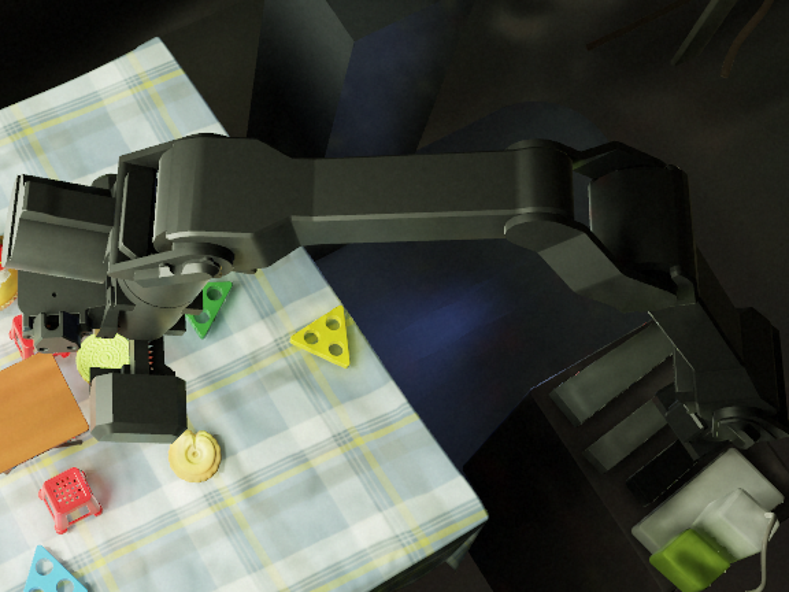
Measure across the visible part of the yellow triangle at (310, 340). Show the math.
Actual size ≈ 4.5 cm
Edges: (290, 343), (346, 336)
Apparent size = √((346 - 290)² + (343 - 336)²) = 56 px
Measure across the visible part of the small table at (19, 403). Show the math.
Actual size ≈ 7.0 cm
Edges: (2, 368), (43, 452)
Apparent size = √((43 - 2)² + (452 - 368)²) = 93 px
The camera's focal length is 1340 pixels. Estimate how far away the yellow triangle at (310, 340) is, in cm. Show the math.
Depth = focal length · actual size / apparent size = 1340 · 4.5 / 56 = 107.7 cm
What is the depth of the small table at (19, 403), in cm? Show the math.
Depth = focal length · actual size / apparent size = 1340 · 7.0 / 93 = 100.9 cm
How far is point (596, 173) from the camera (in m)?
0.78
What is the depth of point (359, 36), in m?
1.19
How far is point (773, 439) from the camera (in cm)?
100.1
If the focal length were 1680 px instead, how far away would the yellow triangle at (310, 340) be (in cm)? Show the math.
Depth = focal length · actual size / apparent size = 1680 · 4.5 / 56 = 135.0 cm
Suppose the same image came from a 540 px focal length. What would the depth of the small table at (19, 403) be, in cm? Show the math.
Depth = focal length · actual size / apparent size = 540 · 7.0 / 93 = 40.6 cm
